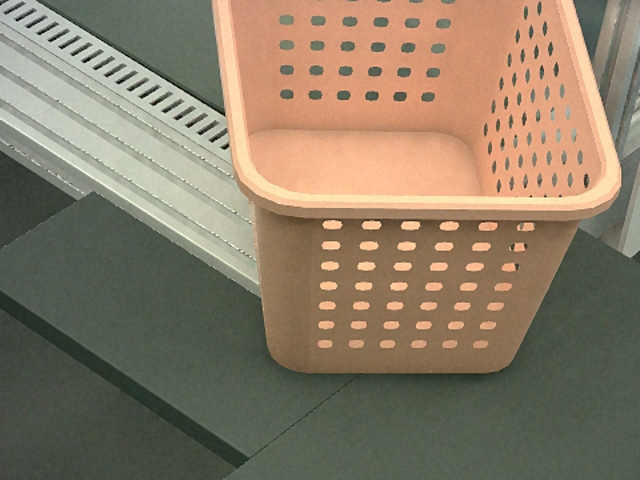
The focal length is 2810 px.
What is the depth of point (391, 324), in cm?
198.6
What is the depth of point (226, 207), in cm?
206.6
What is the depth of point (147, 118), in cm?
213.2
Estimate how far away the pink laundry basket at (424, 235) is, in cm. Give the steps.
Actual span ≈ 25.0 cm
Edges: (239, 186), (620, 186)
Span in pixels = 620 - 239 = 381 px
Depth = focal length · actual span / span in pixels = 2810 · 25.0 / 381 = 184.4 cm
